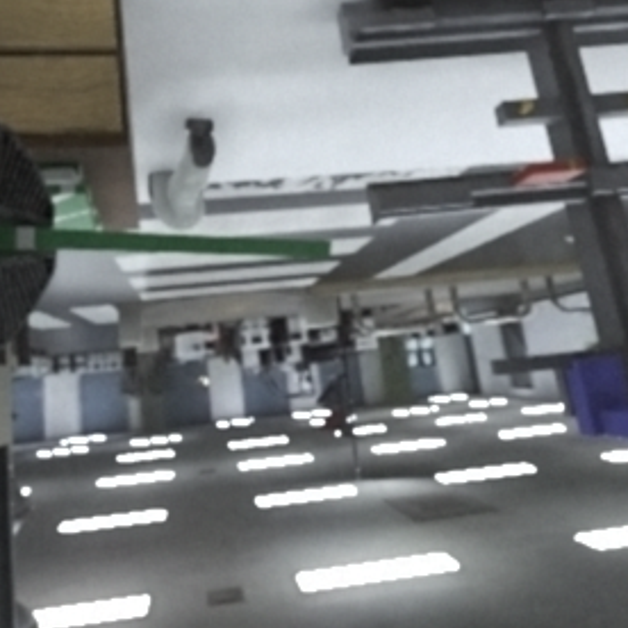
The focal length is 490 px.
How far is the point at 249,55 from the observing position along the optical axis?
39.6 centimetres

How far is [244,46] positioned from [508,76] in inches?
11.20

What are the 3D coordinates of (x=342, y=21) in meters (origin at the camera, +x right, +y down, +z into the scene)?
(0.017, -0.215, 0.344)

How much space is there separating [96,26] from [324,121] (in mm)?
312

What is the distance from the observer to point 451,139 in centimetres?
65.9

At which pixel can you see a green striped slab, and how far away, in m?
(221, 244), 0.178 m

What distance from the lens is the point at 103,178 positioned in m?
0.31

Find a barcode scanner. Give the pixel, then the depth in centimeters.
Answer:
(189, 178), 49.9 centimeters

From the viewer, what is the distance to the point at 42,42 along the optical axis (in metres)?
0.26

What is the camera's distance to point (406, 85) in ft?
1.63

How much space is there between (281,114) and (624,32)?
307 mm

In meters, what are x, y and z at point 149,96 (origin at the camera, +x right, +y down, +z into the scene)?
(-0.159, -0.209, 0.426)

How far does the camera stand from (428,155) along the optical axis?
70.2 centimetres

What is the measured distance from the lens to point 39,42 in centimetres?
25.5

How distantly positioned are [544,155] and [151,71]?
24.18 inches

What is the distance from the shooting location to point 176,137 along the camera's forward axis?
515mm
